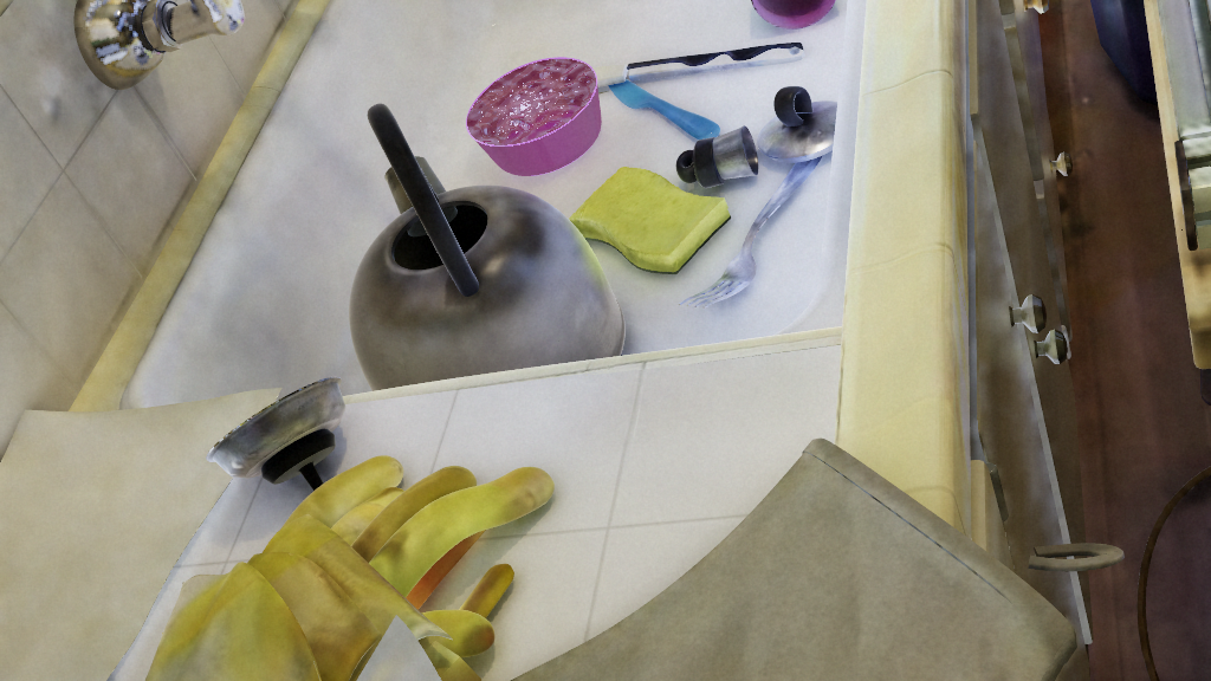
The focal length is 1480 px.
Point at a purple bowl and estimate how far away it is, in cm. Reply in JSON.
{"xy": [532, 117], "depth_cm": 126.4}
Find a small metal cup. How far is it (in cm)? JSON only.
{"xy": [724, 160], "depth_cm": 116.2}
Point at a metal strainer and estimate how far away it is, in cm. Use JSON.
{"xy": [302, 429], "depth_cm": 77.4}
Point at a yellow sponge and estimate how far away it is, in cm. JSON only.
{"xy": [649, 218], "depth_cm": 115.0}
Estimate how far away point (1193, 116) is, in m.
0.71
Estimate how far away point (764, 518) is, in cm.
64.4
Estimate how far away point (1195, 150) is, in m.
0.69
